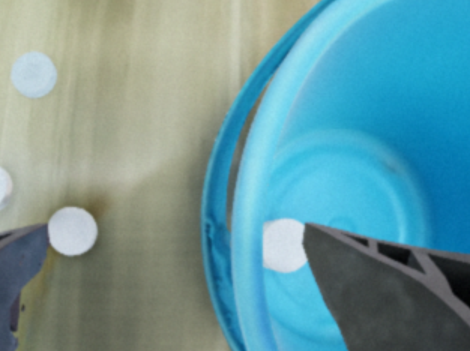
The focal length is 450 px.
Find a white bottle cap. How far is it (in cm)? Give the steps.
Location: (75, 234)
Edges: (72, 207), (72, 255)
Size in the image = 255 - 207 = 48 px
Actual size ≈ 3.1 cm
Distance = focal length · actual size / size in the image = 450 · 3.1 / 48 = 29.1 cm
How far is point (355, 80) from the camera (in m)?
0.217
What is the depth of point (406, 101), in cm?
24.2
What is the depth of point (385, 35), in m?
0.173
